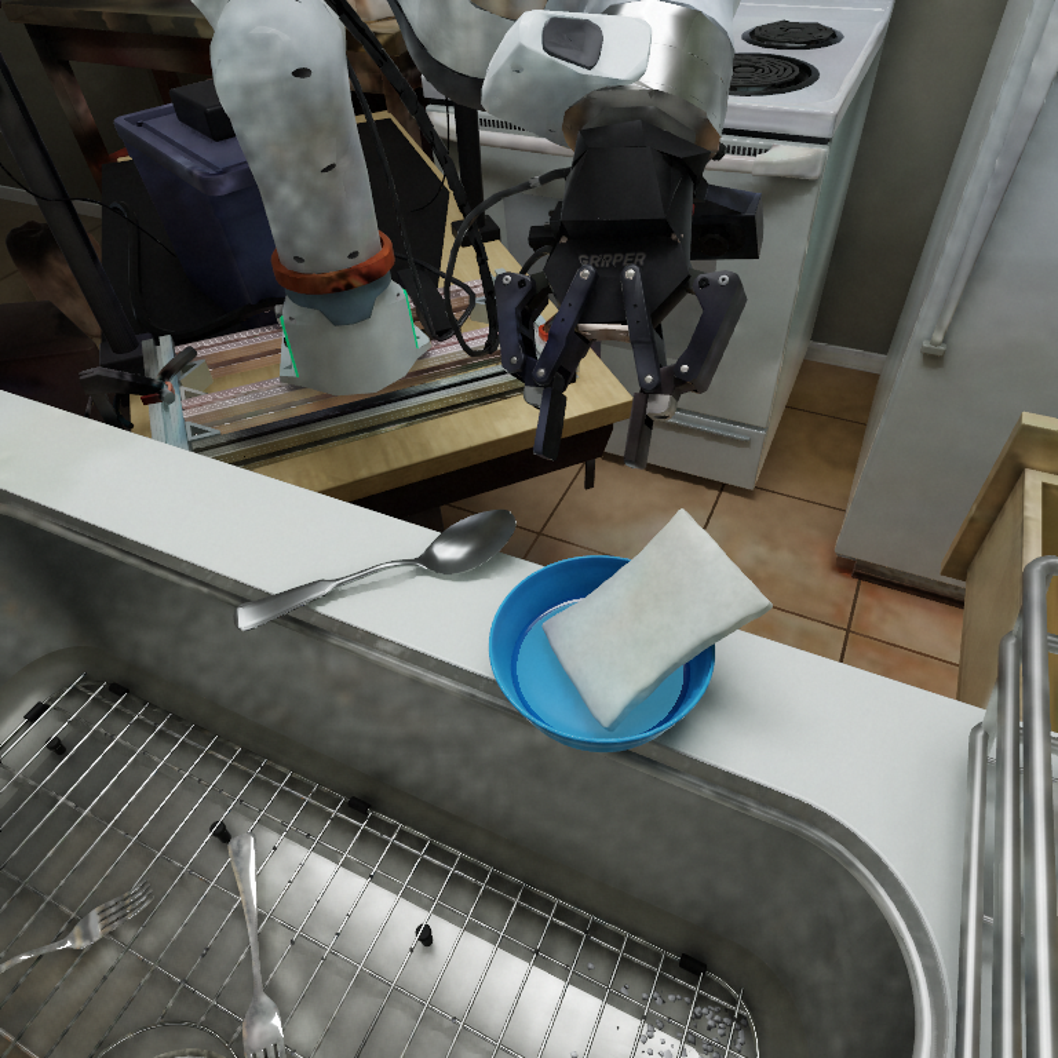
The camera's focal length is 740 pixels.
The white sponge, length end to end?
Answer: The true length of the white sponge, not its pixel size, is 10.4 cm.
Depth of the silver dish rack @ column 1042, row 903 from the viewer?
Answer: The distance between the camera and the silver dish rack @ column 1042, row 903 comes out to 21.6 cm.
Estimate how far the silver dish rack @ column 1042, row 903 lies from the fork @ column 259, row 1024 in the physical scene.
Answer: Going straight from the fork @ column 259, row 1024 to the silver dish rack @ column 1042, row 903 covers 47.1 cm.
